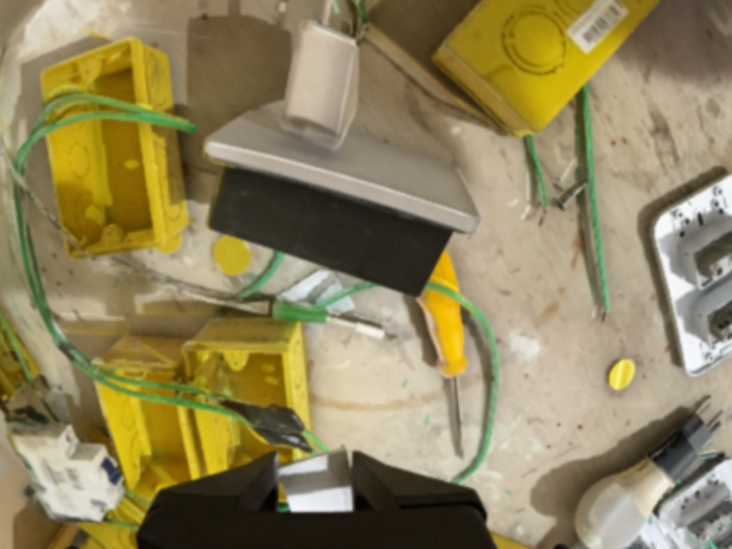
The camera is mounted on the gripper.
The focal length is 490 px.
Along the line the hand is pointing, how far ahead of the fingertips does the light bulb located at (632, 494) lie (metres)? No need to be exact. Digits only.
0.07

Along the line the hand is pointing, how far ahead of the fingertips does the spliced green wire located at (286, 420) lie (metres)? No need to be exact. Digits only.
0.06

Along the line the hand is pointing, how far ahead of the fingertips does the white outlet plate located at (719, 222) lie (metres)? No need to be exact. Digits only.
0.07

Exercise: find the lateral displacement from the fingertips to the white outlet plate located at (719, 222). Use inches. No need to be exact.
right by 10

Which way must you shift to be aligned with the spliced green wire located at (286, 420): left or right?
left

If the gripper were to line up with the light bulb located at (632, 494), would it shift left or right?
right

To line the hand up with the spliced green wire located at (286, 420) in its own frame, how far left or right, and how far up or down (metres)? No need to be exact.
left by 0.01; down by 0.01

